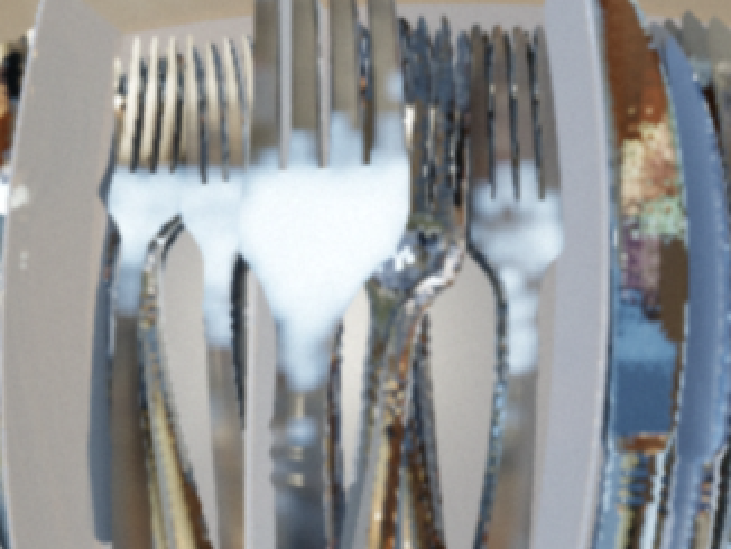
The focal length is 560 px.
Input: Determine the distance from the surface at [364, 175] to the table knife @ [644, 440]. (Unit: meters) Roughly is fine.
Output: 0.09 m
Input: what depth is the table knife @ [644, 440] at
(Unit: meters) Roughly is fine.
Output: 0.12 m
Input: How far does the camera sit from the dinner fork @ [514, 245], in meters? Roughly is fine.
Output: 0.14 m
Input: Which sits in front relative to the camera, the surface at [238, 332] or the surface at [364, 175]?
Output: the surface at [364, 175]
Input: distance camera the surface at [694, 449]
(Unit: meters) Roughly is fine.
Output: 0.12 m
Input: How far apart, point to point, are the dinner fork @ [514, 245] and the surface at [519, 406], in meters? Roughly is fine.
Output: 0.04 m
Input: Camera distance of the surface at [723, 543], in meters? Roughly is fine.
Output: 0.12 m
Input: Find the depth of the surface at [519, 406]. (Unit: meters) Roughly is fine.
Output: 0.13 m
